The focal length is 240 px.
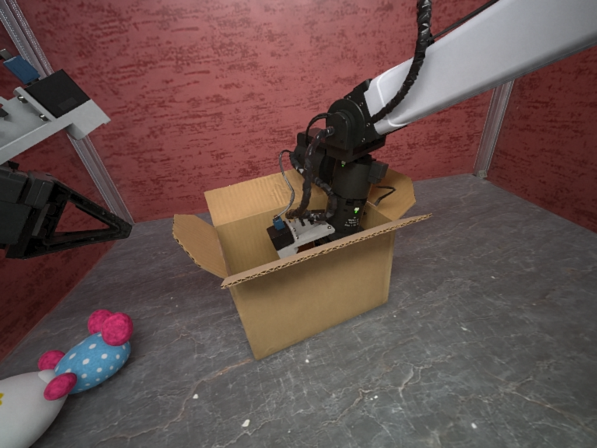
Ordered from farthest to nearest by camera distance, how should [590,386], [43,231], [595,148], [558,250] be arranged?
[595,148]
[558,250]
[590,386]
[43,231]

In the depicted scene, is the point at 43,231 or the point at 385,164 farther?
the point at 385,164

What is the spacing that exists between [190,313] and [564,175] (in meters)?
0.903

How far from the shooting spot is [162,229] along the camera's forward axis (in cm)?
72.6

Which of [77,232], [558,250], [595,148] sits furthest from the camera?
[595,148]

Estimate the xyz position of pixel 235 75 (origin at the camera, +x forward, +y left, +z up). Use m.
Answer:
(0.632, 0.164, 0.384)

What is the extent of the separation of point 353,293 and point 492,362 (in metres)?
0.191

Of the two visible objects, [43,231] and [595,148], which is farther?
[595,148]

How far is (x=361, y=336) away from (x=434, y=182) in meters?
0.618

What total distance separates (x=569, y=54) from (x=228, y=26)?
2.135 feet

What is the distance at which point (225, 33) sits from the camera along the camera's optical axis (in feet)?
1.923

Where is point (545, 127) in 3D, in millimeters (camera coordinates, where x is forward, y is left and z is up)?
(622, -629, 245)

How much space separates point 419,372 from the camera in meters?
0.314

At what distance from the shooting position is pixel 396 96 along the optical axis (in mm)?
220

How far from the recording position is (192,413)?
305mm

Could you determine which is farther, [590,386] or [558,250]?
[558,250]

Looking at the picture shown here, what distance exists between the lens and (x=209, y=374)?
34.4 cm

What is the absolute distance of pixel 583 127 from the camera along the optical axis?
1.782ft

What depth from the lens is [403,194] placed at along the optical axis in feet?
1.144

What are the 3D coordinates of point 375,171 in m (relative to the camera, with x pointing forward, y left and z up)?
(0.312, -0.098, 0.067)

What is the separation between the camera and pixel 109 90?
0.632m

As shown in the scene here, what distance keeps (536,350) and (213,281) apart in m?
0.527

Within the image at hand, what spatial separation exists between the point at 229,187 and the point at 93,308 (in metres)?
0.378
